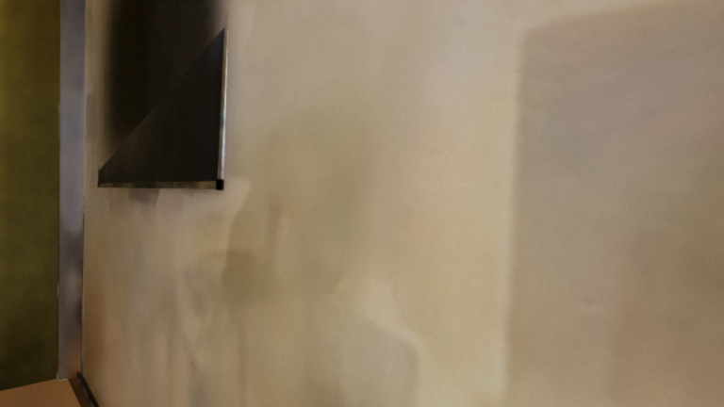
Are the camera and point (612, 73) separated by more than 700 millimetres?
nope
Are the camera and point (456, 382) separated by more than 300 millimetres?
yep
Are the camera and point (439, 71) separated by more than 300 millimetres?
yep
Are the camera and point (349, 222) separated by more than 360 millimetres?
yep
Are the camera and point (188, 20) separated by more than 700 millimetres?
yep
